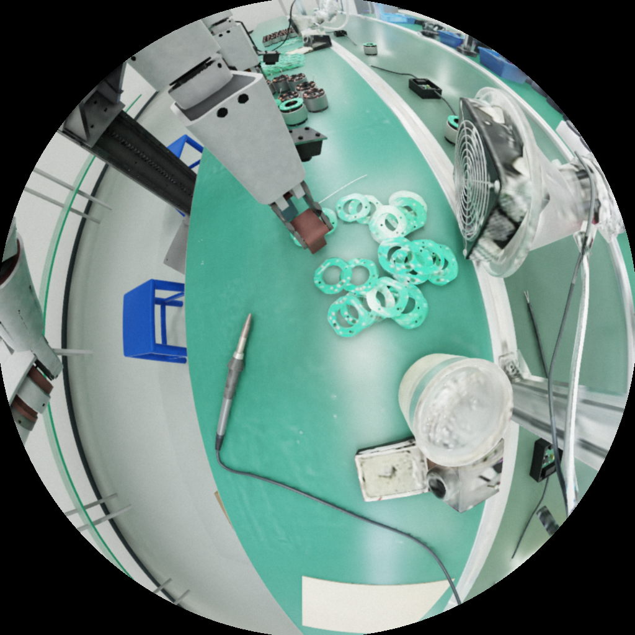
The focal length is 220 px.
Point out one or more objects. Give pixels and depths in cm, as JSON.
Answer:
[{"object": "tip cleaning sponge", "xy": [400, 478], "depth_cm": 18.8}, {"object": "stator", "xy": [314, 98], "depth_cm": 25.5}, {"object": "grey soldering iron", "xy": [229, 392], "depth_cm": 24.8}, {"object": "fume extractor fan", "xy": [522, 216], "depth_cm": 9.4}, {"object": "whitish round container", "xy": [439, 390], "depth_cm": 15.3}]

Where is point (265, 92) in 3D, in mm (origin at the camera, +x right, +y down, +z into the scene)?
(-24, -102, 61)

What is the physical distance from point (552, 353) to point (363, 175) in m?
0.370

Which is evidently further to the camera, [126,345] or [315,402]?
[126,345]

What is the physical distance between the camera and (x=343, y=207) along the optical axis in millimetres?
251

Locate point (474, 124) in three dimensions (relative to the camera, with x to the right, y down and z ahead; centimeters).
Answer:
(11.8, -14.6, 8.9)

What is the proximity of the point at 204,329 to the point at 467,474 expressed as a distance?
1.158 feet

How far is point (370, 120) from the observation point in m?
0.263

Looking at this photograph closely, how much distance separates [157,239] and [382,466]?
2.013 m

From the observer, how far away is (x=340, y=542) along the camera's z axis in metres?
0.201

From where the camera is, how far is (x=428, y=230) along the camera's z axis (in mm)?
226

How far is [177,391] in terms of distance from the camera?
3.856 feet

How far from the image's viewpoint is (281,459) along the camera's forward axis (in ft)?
0.776

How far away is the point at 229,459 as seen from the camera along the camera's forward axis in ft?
0.831

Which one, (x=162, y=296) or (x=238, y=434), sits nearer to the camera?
(x=238, y=434)

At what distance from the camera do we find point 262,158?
9.7cm

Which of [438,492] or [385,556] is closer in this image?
[438,492]

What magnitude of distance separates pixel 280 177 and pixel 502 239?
179mm
